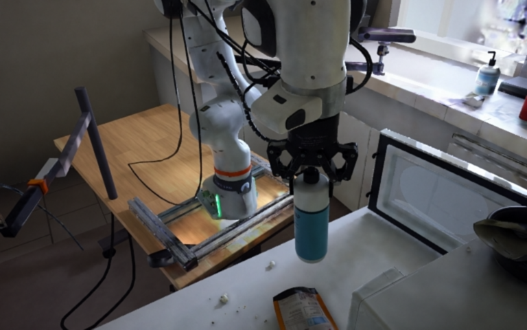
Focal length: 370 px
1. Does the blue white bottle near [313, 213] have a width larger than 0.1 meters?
No.
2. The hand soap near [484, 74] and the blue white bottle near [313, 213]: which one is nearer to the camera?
blue white bottle
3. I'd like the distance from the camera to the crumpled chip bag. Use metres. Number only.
0.650
